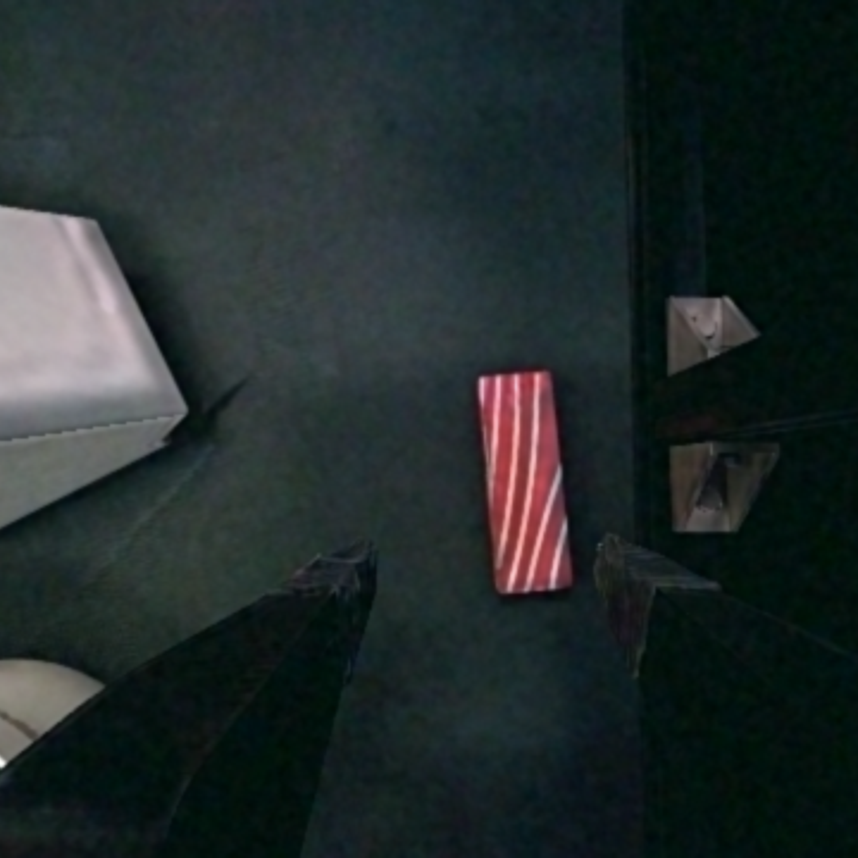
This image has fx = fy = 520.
Q: From this photo, how wide is the red striped block at x=525, y=418 (centimetres)? Number only.
A: 2.6
Q: Tell me how long the red striped block at x=525, y=418 is, end to end. (in centimetres) Number only.
A: 7.5
